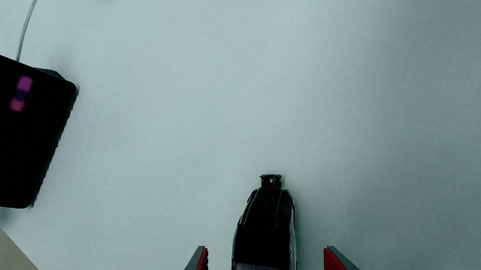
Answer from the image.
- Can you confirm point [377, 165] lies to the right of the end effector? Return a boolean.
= True
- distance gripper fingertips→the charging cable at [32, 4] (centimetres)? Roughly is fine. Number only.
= 45
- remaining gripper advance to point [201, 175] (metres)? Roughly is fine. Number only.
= 0.09
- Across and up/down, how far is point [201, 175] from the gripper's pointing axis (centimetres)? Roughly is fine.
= left: 7, up: 5
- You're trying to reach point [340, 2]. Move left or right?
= right
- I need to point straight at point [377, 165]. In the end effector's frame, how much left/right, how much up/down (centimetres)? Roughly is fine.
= right: 11, up: 7
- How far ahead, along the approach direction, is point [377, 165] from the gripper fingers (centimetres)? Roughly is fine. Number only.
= 3
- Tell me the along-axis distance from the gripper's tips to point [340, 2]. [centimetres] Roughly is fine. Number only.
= 3
